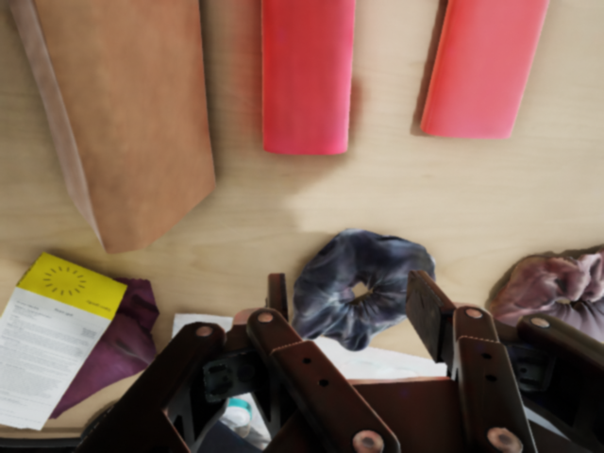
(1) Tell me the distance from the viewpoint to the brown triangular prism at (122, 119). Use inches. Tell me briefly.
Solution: Roughly 5.5 inches.
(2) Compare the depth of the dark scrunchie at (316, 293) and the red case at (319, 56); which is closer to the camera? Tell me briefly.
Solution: The red case, by the look of it.
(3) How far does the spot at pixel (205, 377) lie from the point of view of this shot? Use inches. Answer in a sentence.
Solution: The depth is 4.4 inches.
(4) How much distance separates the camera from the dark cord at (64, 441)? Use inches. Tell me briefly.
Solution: Around 12.7 inches.
